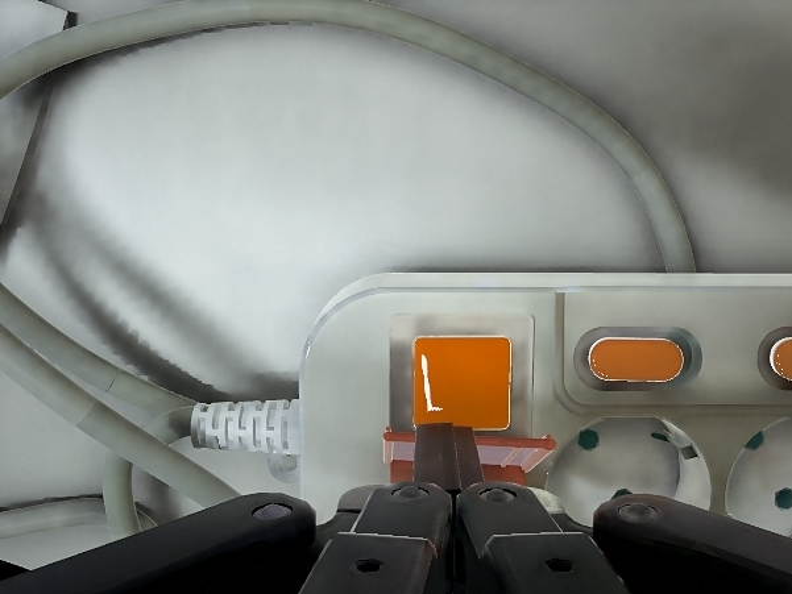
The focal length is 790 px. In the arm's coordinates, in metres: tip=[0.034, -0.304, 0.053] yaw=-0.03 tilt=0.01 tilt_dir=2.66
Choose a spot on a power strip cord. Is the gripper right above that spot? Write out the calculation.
Power strip cord: at (191, 16)
Spot straight below the gripper: (442, 455)
Offset right in the image ~ -0.065 m
Offset up in the image ~ 0.100 m
Image right, in the arm's axes = (cos(yaw), sin(yaw)) = (cos(-0.03), sin(-0.03)) = (1.000, -0.030)
Image up, in the arm's axes = (-sin(yaw), cos(yaw)) = (0.030, 1.000)
Move = offset right * image right + offset up * image up = -0.065 * (1.000, -0.030) + 0.100 * (0.030, 1.000) = (-0.062, 0.102) m
Goal = tip + move = (0.034, -0.304) + (-0.062, 0.102) = (-0.028, -0.202) m
Length of the move = sqrt((-0.062)**2 + 0.102**2) = 0.119 m
Lined up (within 0.02 m)? 0.119 >= 0.02, so no
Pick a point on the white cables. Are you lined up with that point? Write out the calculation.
White cables: at (34, 515)
Spot straight below the gripper: (442, 455)
Offset right in the image ~ -0.114 m
Offset up in the image ~ -0.034 m
Image right, in the arm's axes = (cos(yaw), sin(yaw)) = (cos(-0.03), sin(-0.03)) = (1.000, -0.030)
Image up, in the arm's axes = (-sin(yaw), cos(yaw)) = (0.030, 1.000)
Move = offset right * image right + offset up * image up = -0.114 * (1.000, -0.030) + (-0.034) * (0.030, 1.000) = (-0.115, -0.031) m
Goal = tip + move = (0.034, -0.304) + (-0.115, -0.031) = (-0.081, -0.335) m
Length of the move = sqrt((-0.115)**2 + (-0.031)**2) = 0.119 m
Lined up (within 0.02 m)? 0.119 >= 0.02, so no
